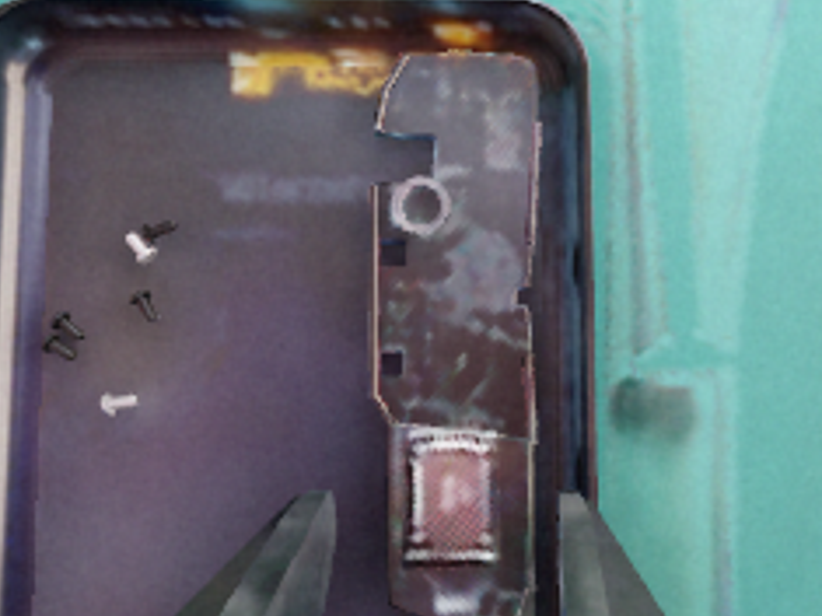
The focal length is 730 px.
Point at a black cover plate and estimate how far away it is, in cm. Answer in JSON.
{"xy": [487, 418], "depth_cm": 9.1}
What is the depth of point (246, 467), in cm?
9.3
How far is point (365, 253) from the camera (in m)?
0.10
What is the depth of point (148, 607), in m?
0.09
